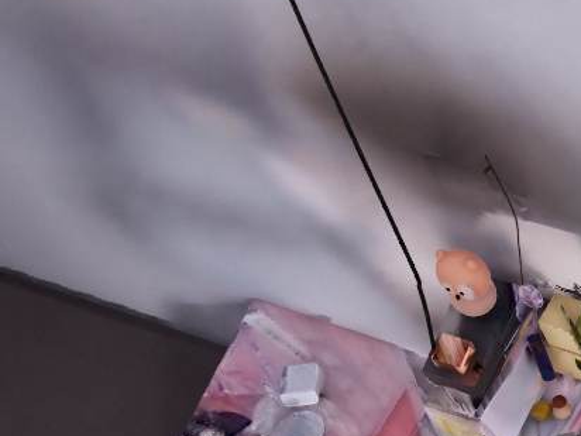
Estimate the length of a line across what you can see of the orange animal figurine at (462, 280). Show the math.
Actual span ~ 5.6 cm
Edge pixels: (445, 289), (487, 268)
Apparent span = sqrt((487 - 445)**2 + (289 - 268)**2) = 47 px
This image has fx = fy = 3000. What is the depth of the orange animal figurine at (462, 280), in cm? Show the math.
Depth = focal length * actual span / apparent span = 3000 * 5.6 / 47 = 357.4 cm
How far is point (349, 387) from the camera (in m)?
3.941
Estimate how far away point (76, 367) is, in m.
4.330
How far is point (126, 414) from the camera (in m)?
4.246
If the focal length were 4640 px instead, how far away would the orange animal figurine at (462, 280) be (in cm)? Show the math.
Depth = focal length * actual span / apparent span = 4640 * 5.6 / 47 = 552.9 cm
